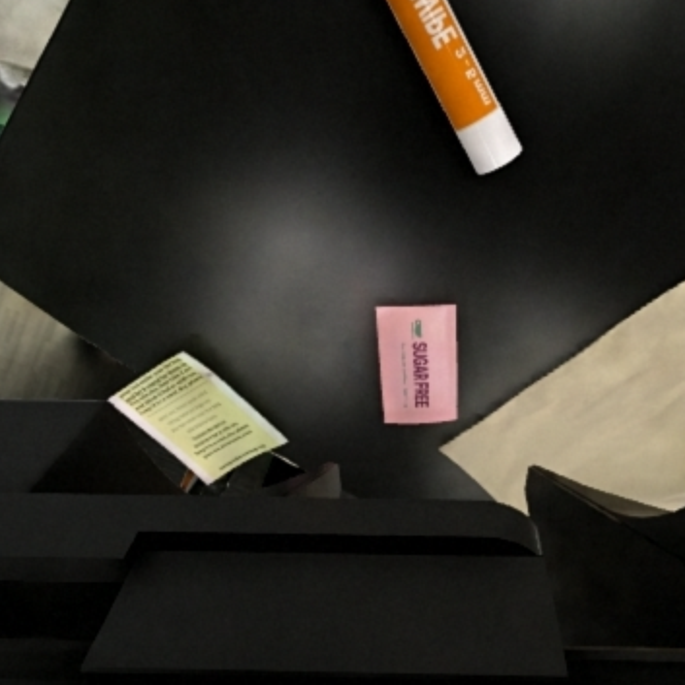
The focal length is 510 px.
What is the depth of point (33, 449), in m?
0.04
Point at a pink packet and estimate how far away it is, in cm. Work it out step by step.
Location: (408, 344)
Edges: (380, 363), (455, 363)
Size in the image = 455 - 380 = 75 px
Real size ≈ 3.3 cm
Distance from the camera = focal length · real size / size in the image = 510 · 3.3 / 75 = 22.4 cm
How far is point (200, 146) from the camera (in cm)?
19.2
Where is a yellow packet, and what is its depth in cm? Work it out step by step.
Location: (177, 385)
Edges: (146, 374), (247, 459)
Size in the image = √((247 - 146)² + (459 - 374)²) = 132 px
Real size ≈ 6.2 cm
Distance from the camera = focal length · real size / size in the image = 510 · 6.2 / 132 = 24.0 cm
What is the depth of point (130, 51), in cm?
17.9
